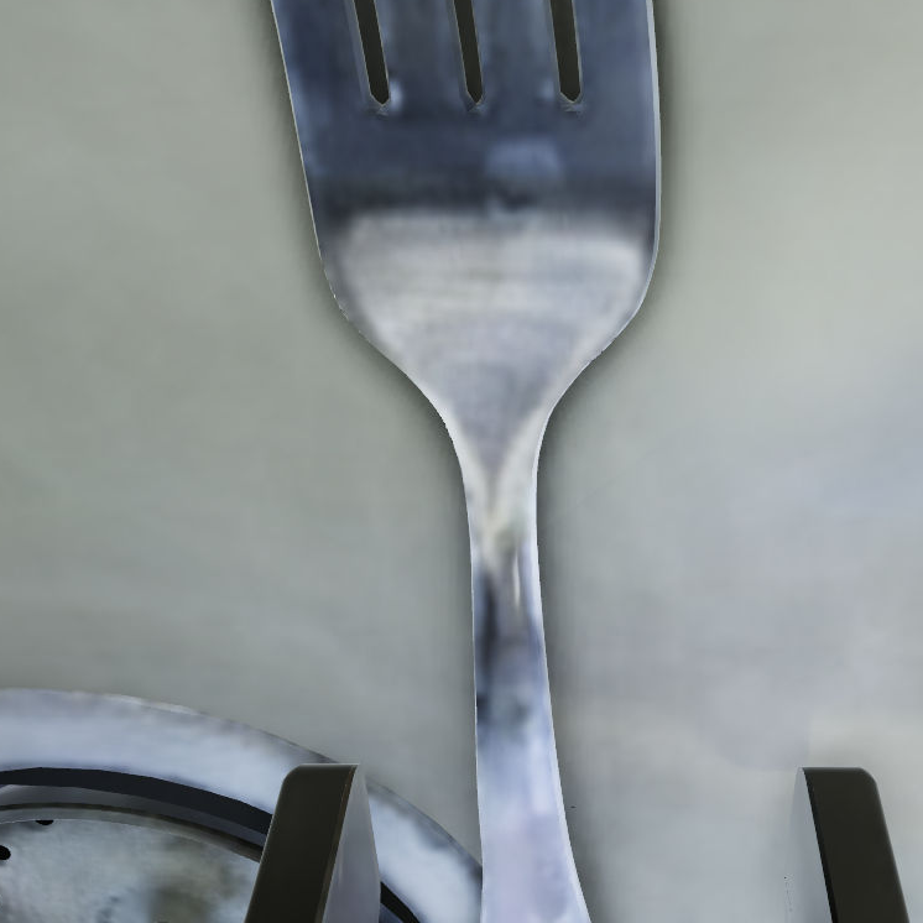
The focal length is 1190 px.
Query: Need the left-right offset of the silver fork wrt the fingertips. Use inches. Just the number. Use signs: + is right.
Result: -0.4
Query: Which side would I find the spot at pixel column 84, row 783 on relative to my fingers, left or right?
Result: left
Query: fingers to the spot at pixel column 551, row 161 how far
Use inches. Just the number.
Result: 2.5
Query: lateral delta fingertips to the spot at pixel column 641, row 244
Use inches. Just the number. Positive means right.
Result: +0.2
